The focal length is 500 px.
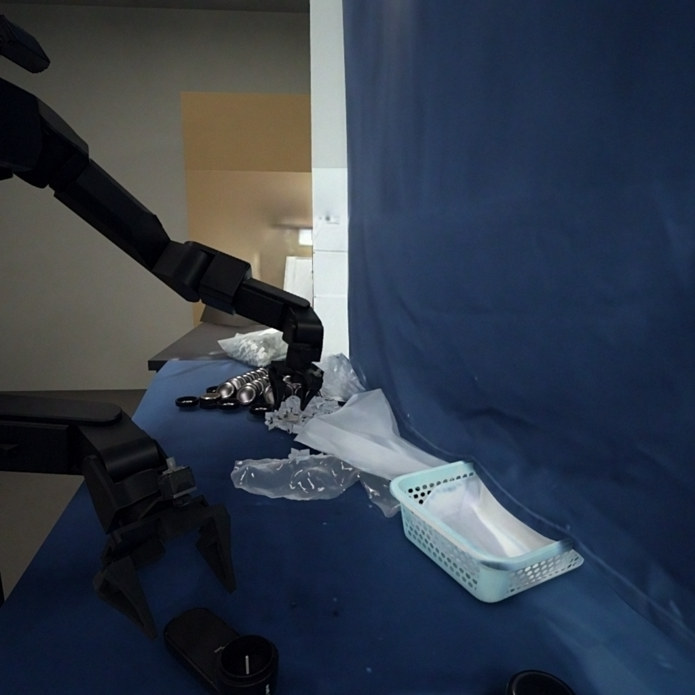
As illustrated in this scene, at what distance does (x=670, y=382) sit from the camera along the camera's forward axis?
0.508 meters

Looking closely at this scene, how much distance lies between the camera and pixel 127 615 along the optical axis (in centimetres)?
48.6

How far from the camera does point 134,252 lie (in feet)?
3.332

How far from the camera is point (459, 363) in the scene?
890mm

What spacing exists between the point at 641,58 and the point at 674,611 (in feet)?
1.795

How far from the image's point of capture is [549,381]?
687 mm

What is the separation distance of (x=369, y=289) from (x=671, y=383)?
0.808 metres

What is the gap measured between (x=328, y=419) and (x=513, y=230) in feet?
1.733

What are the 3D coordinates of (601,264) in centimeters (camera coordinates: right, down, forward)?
(29.0, -9.5, 57.5)

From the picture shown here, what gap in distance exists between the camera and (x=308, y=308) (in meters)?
1.089

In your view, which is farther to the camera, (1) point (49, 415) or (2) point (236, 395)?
(2) point (236, 395)

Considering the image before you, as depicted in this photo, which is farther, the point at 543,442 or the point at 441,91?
the point at 441,91

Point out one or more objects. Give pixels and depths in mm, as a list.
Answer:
- clear plastic bag [316, 478]: 857 mm
- white sheet [372, 440]: 941 mm
- light blue plastic basket [491, 574]: 568 mm

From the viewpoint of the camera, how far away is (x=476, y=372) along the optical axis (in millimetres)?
851

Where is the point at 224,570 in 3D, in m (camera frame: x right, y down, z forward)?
(-0.130, 0.237, 0.537)

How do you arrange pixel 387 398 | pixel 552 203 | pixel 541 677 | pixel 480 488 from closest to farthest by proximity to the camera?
pixel 541 677 → pixel 552 203 → pixel 480 488 → pixel 387 398

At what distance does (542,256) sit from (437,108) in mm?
366

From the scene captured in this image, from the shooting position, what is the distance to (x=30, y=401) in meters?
0.582
